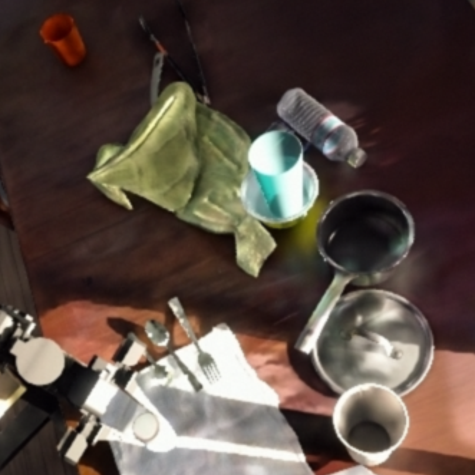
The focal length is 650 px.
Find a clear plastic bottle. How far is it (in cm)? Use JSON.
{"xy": [327, 141], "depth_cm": 115.5}
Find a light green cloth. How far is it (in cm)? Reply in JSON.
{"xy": [193, 138], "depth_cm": 122.3}
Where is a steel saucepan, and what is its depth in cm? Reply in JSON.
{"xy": [372, 226], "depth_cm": 113.4}
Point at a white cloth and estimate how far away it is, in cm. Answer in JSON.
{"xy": [256, 455], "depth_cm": 105.0}
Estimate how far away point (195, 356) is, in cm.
113.5
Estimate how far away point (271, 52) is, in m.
1.322
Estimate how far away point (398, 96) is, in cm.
121.3
